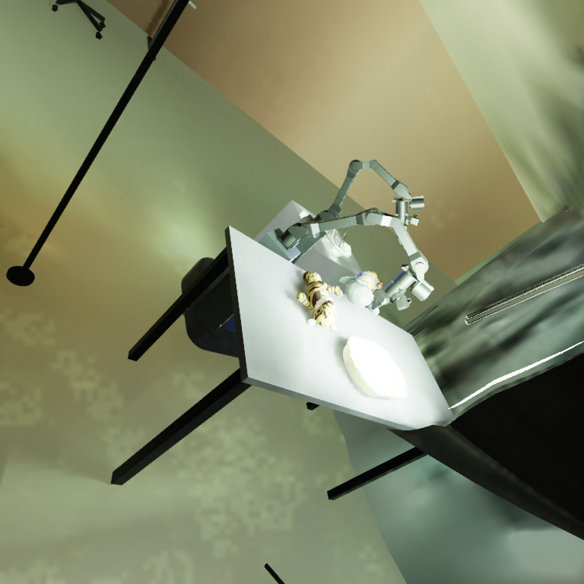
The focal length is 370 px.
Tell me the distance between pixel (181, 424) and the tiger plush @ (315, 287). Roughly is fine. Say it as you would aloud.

Two feet.

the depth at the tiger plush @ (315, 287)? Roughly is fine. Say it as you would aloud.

Four feet.

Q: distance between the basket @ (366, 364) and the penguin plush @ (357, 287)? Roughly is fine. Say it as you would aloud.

One foot.

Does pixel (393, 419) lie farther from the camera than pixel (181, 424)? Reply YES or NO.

YES.

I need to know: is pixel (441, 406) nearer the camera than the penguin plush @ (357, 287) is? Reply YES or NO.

NO.

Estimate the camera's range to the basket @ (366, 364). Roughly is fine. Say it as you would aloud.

Four feet.

